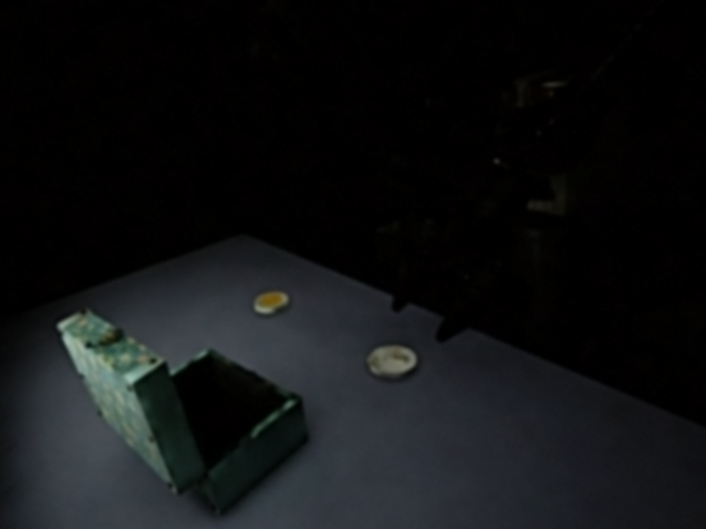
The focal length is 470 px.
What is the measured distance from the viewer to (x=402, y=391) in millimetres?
572

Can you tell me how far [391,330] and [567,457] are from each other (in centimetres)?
25.9

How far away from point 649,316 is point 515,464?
13.51 inches

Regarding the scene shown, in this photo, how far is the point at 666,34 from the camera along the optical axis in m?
0.548

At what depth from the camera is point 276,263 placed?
0.945 m

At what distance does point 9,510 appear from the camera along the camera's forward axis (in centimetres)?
41.2

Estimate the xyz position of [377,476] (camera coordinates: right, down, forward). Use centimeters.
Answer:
(1.2, 19.9, 46.2)

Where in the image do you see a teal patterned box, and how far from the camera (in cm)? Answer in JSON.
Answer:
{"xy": [204, 408], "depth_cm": 54.3}

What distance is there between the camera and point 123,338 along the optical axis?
1.223 ft

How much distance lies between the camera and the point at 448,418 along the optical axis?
0.532 meters

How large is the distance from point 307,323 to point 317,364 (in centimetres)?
10.9

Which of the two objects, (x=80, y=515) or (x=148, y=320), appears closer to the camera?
(x=80, y=515)

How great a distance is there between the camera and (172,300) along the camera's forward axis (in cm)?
82.5

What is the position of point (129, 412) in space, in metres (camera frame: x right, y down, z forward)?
(-0.193, 0.128, 0.364)

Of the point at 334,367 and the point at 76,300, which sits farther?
the point at 76,300

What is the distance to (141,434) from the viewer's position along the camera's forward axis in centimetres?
36.8

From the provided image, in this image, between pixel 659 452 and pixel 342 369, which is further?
pixel 342 369

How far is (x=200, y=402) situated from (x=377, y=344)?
0.814 ft
